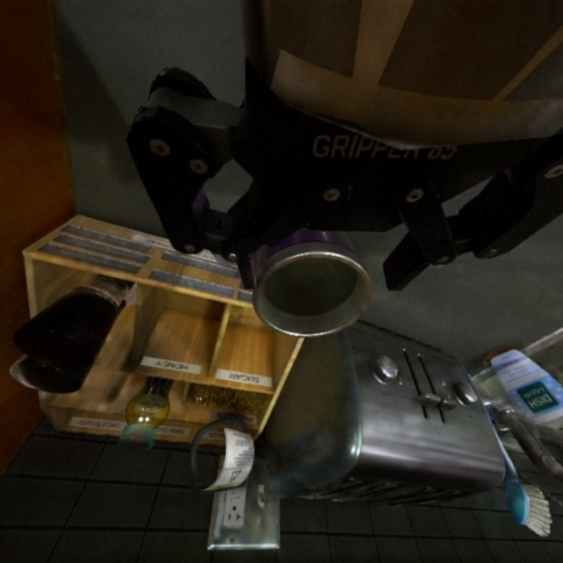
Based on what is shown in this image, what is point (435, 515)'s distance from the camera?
0.505 metres

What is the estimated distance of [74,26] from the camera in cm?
18.7

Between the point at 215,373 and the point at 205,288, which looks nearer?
the point at 205,288

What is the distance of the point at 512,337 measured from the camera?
45.2 centimetres

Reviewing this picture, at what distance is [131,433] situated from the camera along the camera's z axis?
0.888ft

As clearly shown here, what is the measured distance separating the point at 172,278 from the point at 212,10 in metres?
0.228

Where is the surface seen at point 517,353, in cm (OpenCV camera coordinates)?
(44.4, 13.5, 44.2)

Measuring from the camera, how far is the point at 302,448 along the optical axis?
1.052 feet

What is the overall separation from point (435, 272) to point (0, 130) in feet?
1.569

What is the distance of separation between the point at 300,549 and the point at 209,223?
53.8 centimetres

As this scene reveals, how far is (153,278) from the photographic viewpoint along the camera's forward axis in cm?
24.5

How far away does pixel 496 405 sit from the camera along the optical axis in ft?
2.113

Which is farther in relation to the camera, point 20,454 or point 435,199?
point 20,454

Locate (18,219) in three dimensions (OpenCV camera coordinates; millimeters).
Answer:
(-234, -55, 209)

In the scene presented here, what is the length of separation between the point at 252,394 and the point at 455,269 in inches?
13.70

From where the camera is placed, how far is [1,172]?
0.181m

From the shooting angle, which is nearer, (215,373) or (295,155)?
(295,155)
